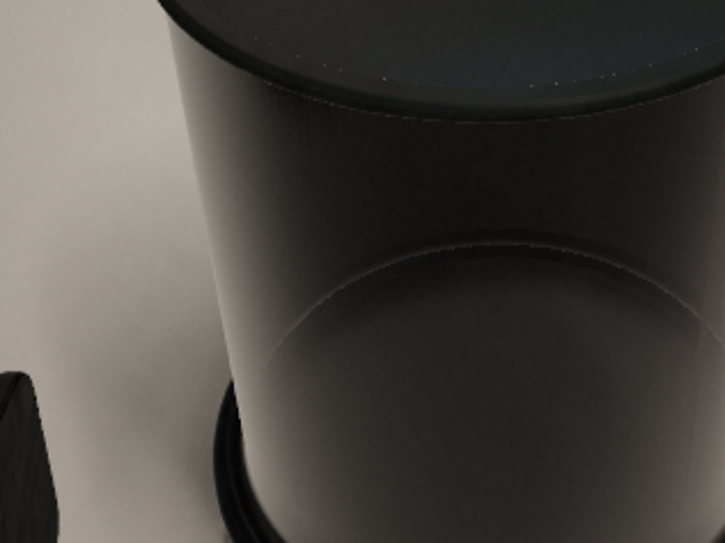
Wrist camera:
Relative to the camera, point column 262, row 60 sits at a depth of 0.152 m.
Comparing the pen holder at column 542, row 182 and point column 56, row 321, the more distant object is point column 56, row 321.
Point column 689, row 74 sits 0.146 m from the camera.
